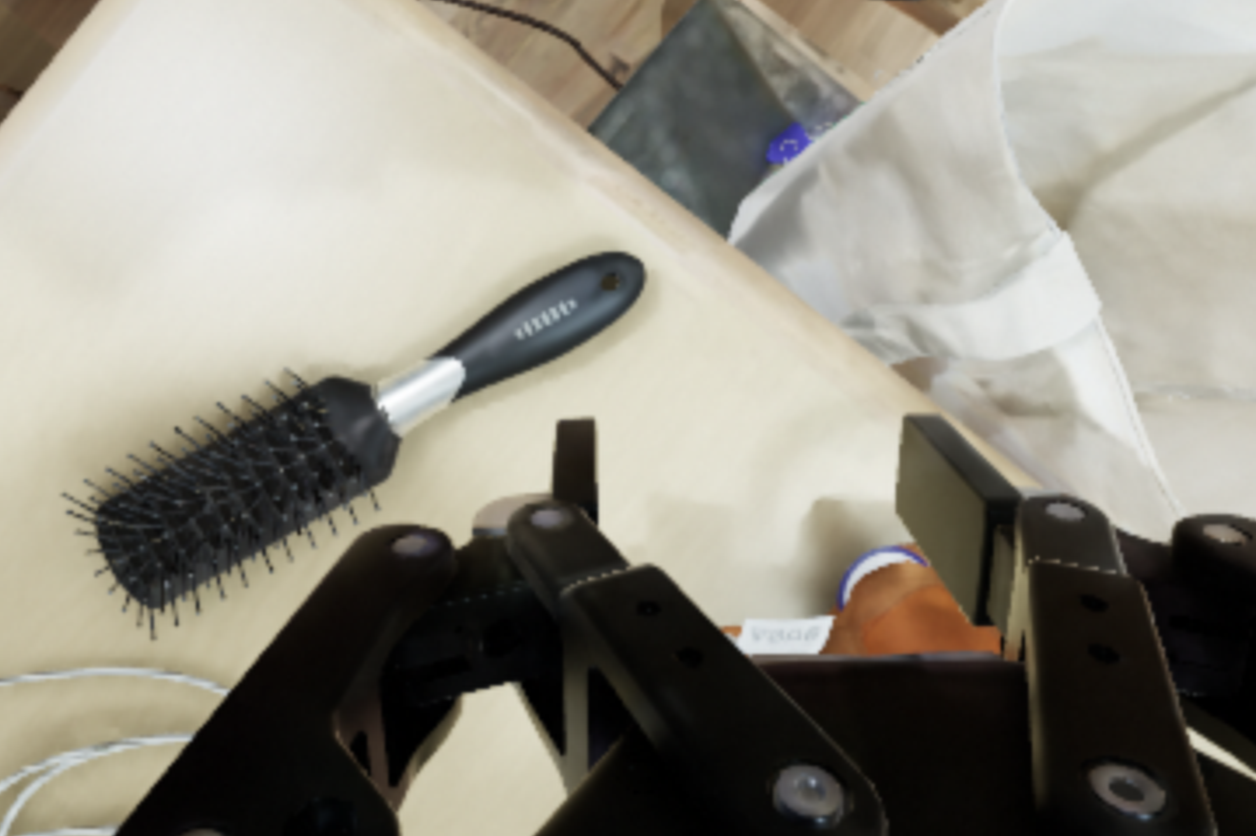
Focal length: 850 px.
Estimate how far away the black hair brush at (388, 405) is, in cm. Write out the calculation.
Physical size ≈ 22.2 cm
Edges: (94, 574), (640, 262)
Size in the image = √((640 − 94)² + (574 − 262)²) = 629 px
Distance from the camera = focal length × physical size ÷ size in the image = 850 × 22.2 ÷ 629 = 30.0 cm
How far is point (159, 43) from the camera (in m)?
0.329
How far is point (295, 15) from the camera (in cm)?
33.0
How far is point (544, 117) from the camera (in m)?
0.333
